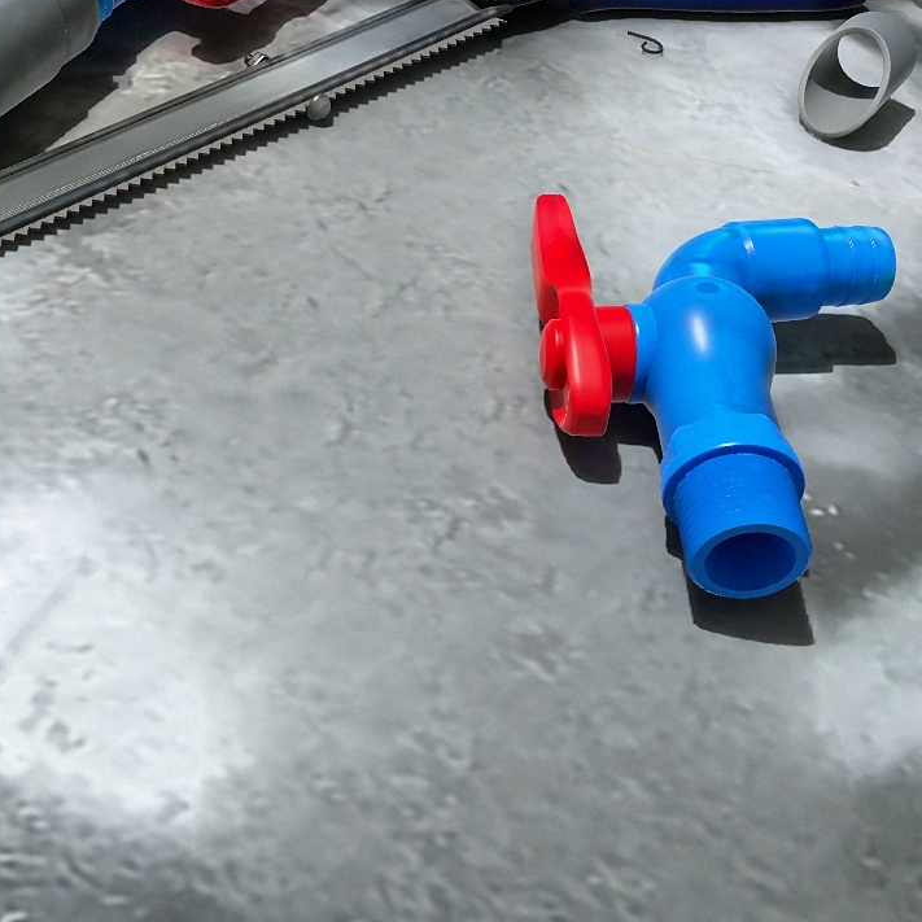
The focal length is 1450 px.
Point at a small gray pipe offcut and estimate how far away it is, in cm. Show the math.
Pixel: (831, 88)
Edges: (804, 122), (903, 22)
Apparent size = √((903 − 804)² + (122 − 22)²) = 141 px
Physical size ≈ 3.7 cm
Distance from the camera = focal length × physical size ÷ apparent size = 1450 × 3.7 ÷ 141 = 38.0 cm
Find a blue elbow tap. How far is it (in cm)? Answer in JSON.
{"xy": [709, 390], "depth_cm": 26.3}
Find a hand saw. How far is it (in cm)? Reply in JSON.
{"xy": [479, 4], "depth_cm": 39.2}
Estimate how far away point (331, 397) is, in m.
0.287
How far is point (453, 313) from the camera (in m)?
0.310
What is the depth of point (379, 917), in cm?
20.9
